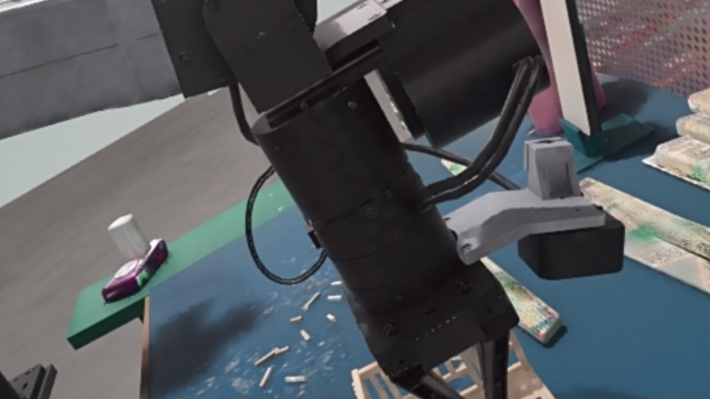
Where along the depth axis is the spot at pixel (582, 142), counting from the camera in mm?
825 mm
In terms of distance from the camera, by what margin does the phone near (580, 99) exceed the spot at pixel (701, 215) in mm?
143 mm
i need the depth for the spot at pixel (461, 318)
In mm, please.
394 mm
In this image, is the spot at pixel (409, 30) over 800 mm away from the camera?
No
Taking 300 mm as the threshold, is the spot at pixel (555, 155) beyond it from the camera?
Yes
